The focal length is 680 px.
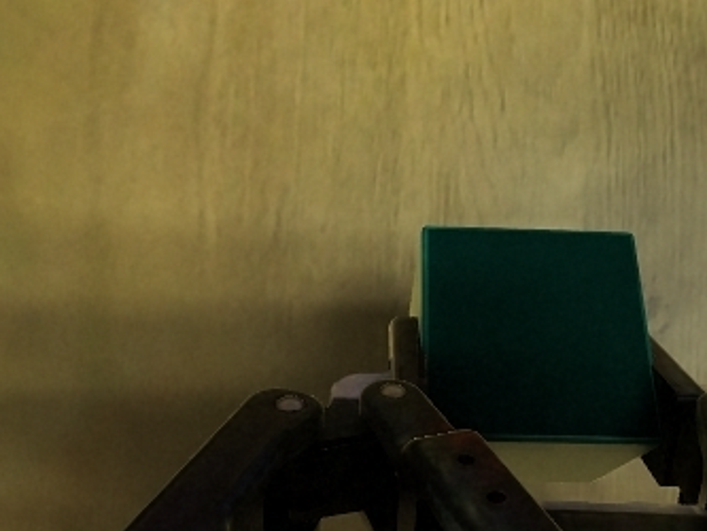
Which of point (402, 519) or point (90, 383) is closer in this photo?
point (402, 519)

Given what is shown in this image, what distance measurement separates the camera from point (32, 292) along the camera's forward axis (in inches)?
9.96

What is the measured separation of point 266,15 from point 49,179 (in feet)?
0.322

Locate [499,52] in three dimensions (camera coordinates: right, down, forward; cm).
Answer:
(5.4, -7.9, 25.3)

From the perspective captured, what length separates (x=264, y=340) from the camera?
0.810ft

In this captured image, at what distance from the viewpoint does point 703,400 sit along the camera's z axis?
123 mm

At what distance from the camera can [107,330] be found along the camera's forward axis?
9.85 inches

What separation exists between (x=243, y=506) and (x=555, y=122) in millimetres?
198

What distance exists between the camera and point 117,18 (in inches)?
10.27

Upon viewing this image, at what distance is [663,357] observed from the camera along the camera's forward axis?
0.477 ft

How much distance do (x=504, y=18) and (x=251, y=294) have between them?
0.451 ft

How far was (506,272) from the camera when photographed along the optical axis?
0.502 feet

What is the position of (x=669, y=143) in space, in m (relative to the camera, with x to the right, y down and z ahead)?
(0.116, -0.045, 0.246)

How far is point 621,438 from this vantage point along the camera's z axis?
136 millimetres

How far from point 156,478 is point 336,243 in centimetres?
10.5

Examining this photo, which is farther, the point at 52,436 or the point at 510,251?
the point at 52,436

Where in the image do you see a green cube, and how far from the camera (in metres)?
[523, 306], 0.149 metres
